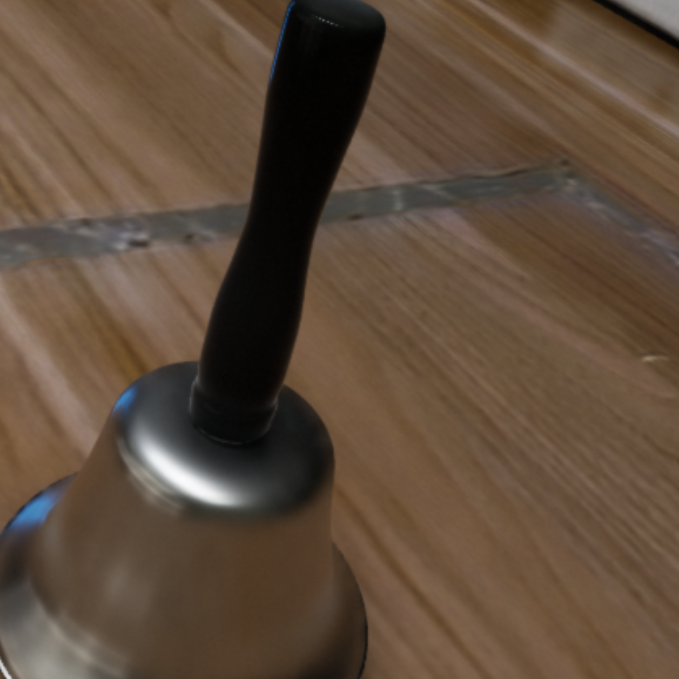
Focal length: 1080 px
<question>Please report the distance between the lens and the handbell seen at 209,532.
A: 177 mm
B: 267 mm</question>
<answer>A</answer>
<question>Any idea how far the spot at pixel 300,605 is from the handbell seen at 209,532?
A: 57 mm
B: 28 mm</question>
<answer>B</answer>
<question>Assess if the spot at pixel 576,448 is at a larger distance from the camera than the spot at pixel 0,452.
A: Yes
B: No</question>
<answer>A</answer>
<question>Please report the distance between the lens and the spot at pixel 300,605.
A: 544 mm
B: 195 mm
C: 325 mm
D: 909 mm</question>
<answer>B</answer>
